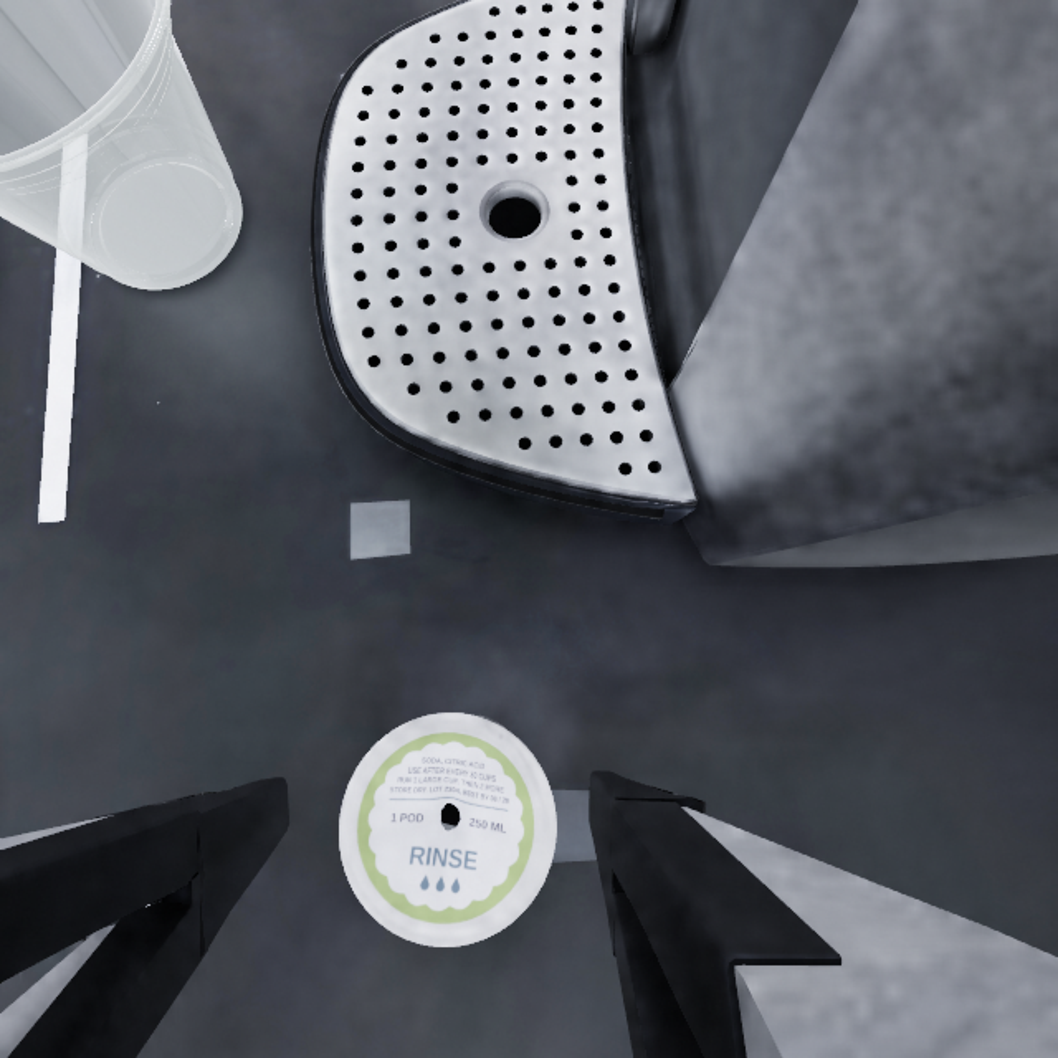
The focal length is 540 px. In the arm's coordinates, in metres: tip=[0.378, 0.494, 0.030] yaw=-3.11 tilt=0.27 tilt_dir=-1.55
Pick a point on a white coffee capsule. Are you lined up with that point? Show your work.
White coffee capsule: pixel (427, 880)
Where the gripper would land: (452, 787)
Error right in the image ≈ -0.006 m
Error up in the image ≈ -0.020 m
Image right, in the arm's axes = (cos(yaw), sin(yaw)) = (cos(-3.11), sin(-3.11)) = (-1.000, -0.032)
Image up, in the arm's axes = (-sin(yaw), cos(yaw)) = (0.032, -1.000)
Move = error right * image right + error up * image up = -0.006 * (-1.000, -0.032) + (-0.020) * (0.032, -1.000) = (0.005, 0.020) m
Target = tip + move = (0.378, 0.494) + (0.005, 0.020) = (0.383, 0.514) m
Length of the move = sqrt(0.005^2 + 0.020^2) = 0.021 m
Lined up (within 0.02 m)? 0.021 >= 0.02, so no
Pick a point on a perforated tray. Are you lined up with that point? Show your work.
Perforated tray: pixel (498, 450)
Where the gripper would land: (452, 787)
Error right in the image ≈ 0.010 m
Error up in the image ≈ 0.086 m
Image right, in the arm's axes = (cos(yaw), sin(yaw)) = (cos(-3.11), sin(-3.11)) = (-1.000, -0.032)
Image up, in the arm's axes = (-sin(yaw), cos(yaw)) = (0.032, -1.000)
Move = error right * image right + error up * image up = 0.010 * (-1.000, -0.032) + 0.086 * (0.032, -1.000) = (-0.007, -0.086) m
Target = tip + move = (0.378, 0.494) + (-0.007, -0.086) = (0.371, 0.408) m
Length of the move = sqrt((-0.007)^2 + (-0.086)^2) = 0.086 m
Lined up (within 0.02 m)? 0.086 >= 0.02, so no
